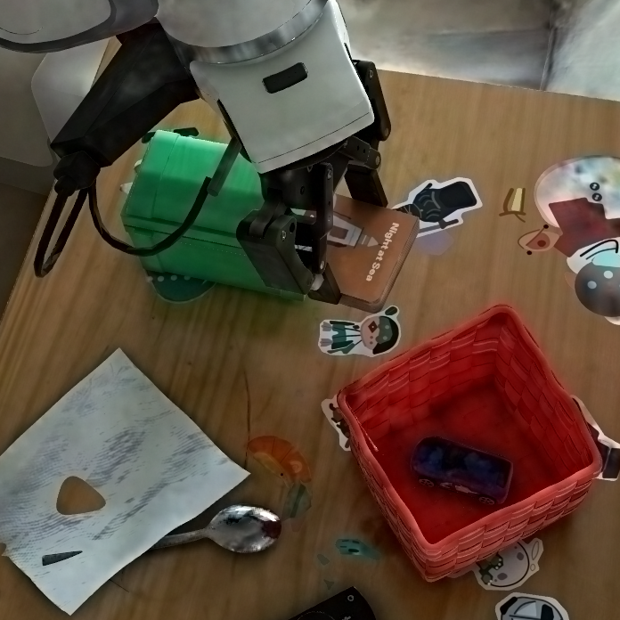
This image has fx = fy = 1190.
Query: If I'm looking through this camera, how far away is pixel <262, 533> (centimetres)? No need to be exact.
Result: 80 cm
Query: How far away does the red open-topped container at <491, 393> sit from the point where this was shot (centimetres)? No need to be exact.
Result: 85 cm
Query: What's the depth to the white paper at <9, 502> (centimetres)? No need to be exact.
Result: 82 cm
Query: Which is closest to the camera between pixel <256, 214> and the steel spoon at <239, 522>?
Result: Pixel <256, 214>
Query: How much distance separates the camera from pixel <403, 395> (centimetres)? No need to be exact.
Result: 82 cm
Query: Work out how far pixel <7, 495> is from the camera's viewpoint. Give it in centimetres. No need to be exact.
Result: 83 cm
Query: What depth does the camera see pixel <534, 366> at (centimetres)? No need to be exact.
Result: 78 cm
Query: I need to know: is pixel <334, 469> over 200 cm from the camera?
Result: No
